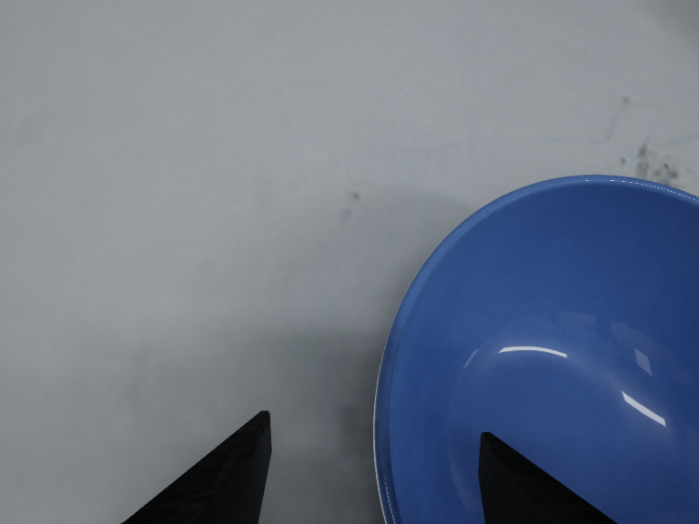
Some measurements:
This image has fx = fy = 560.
the spot at (366, 166) distance from viewpoint: 206 millimeters.
the spot at (592, 225) camera range: 158 millimeters.
farther item, the spot at (588, 186) vs the spot at (631, 281): The spot at (631, 281).
depth to the spot at (515, 29): 241 millimeters.
the spot at (308, 230) camera range: 193 millimeters.
